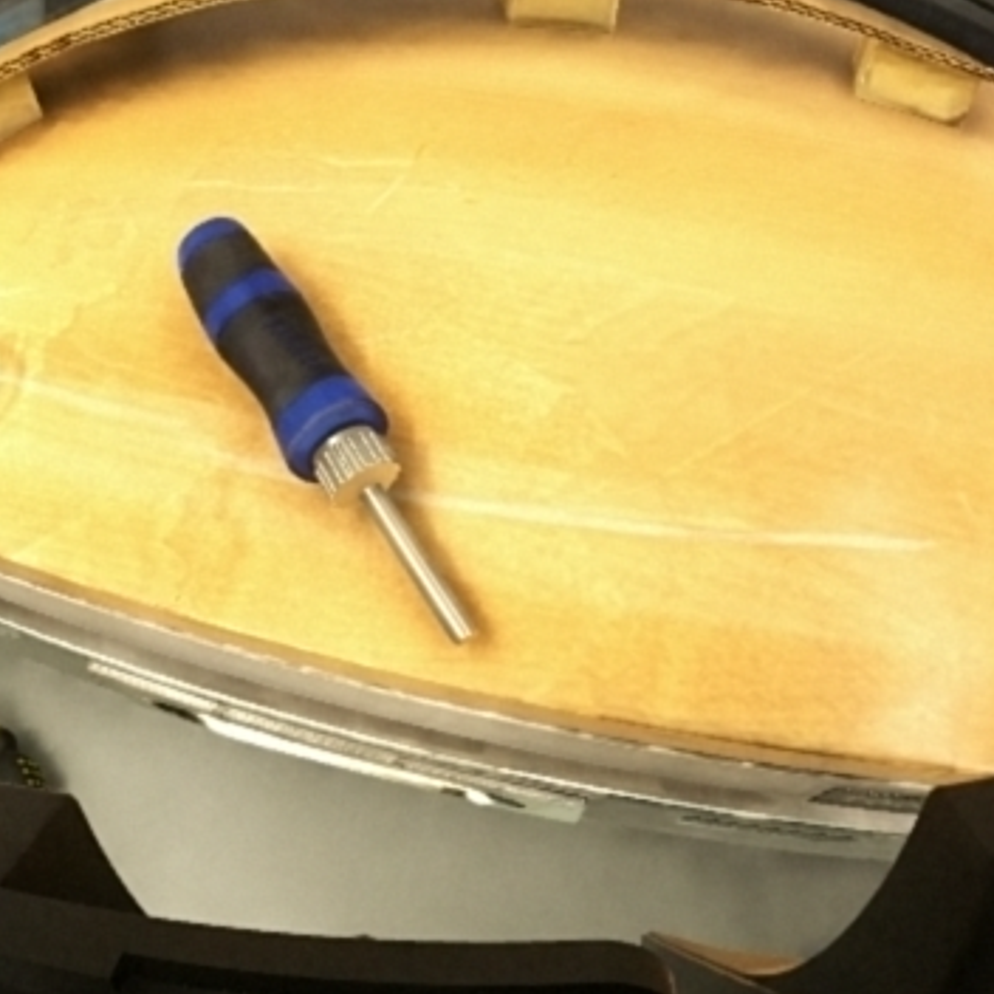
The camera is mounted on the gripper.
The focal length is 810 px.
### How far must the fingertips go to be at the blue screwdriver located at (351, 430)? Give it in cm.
14.4

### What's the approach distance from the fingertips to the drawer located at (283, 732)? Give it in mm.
131

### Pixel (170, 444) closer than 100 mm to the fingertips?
No

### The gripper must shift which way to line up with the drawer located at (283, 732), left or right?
left

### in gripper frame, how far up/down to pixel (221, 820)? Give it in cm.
15.1 down

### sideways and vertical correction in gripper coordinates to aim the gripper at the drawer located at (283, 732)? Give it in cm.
8.1 left, 3.6 down

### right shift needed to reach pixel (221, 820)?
No

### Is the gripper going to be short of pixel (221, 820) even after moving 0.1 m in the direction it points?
Yes

